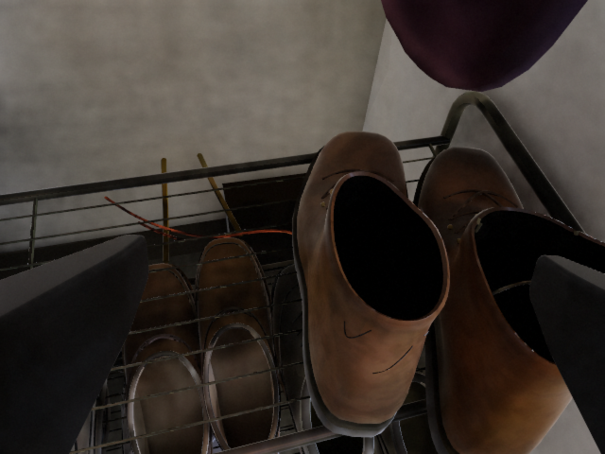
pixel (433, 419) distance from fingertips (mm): 300
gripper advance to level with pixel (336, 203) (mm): 190
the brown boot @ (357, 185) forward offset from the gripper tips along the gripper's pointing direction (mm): 198
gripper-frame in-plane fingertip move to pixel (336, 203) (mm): right 8, then down 59
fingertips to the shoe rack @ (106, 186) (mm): 441
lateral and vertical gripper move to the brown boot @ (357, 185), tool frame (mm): right 21, then down 50
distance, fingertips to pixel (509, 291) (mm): 349
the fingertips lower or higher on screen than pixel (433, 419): higher
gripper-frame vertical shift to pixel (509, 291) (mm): down 166
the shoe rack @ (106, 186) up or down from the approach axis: down
